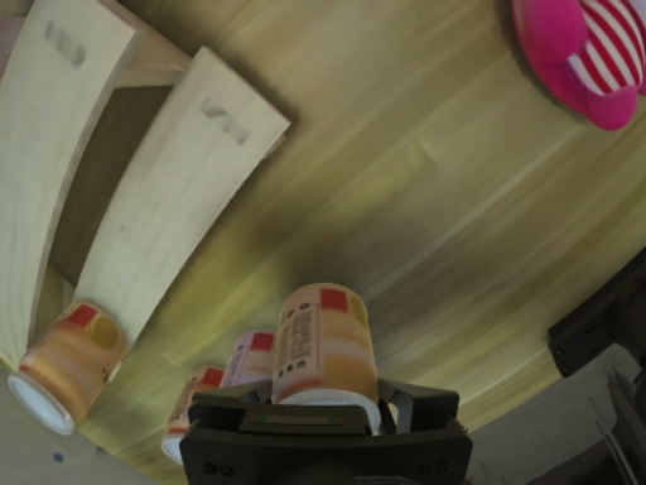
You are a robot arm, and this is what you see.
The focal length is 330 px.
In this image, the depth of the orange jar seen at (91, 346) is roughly 7.6 in.
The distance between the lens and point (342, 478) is 3.2 in.
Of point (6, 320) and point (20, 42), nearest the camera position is point (20, 42).
